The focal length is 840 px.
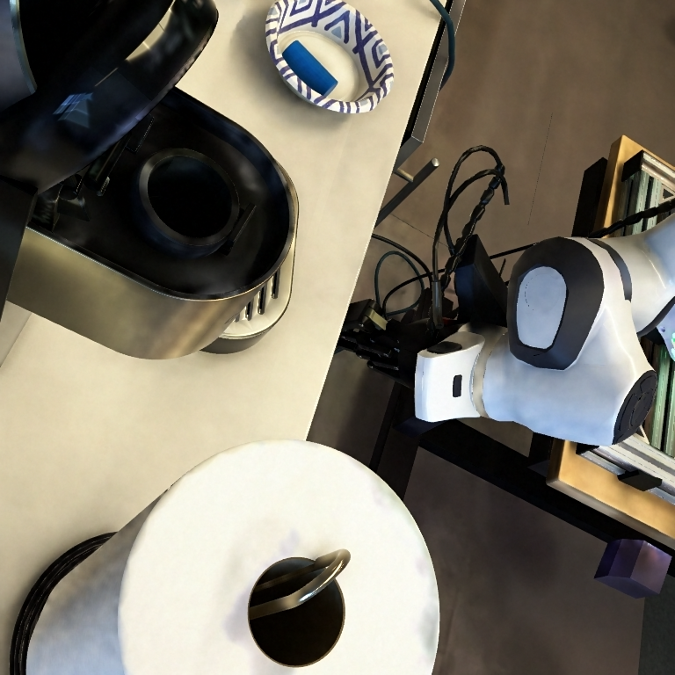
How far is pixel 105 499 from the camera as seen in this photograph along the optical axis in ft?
2.151

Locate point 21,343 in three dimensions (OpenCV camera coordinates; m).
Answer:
(-0.252, 0.005, 0.670)

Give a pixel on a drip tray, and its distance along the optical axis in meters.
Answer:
[232, 347], 0.731 meters

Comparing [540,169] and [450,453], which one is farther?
[540,169]

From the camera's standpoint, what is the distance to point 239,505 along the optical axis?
1.186ft

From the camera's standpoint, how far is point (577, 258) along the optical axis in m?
0.692

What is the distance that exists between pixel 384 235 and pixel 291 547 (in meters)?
1.681

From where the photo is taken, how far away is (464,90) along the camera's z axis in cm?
231.6

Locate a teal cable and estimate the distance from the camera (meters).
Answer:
(452, 36), 1.050 meters

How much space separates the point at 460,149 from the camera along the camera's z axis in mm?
2226

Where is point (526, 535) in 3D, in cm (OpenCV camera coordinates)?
(42.1, 44.2, 187.9)

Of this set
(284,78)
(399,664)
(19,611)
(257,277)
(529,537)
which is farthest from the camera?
(529,537)

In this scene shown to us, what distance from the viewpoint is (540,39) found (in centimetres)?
254.7

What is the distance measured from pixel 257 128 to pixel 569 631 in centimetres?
143.3

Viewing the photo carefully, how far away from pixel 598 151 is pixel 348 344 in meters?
1.815

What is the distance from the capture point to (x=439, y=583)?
1742mm

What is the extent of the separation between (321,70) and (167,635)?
2.207 ft

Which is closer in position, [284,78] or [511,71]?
[284,78]

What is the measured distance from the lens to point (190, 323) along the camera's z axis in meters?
0.450
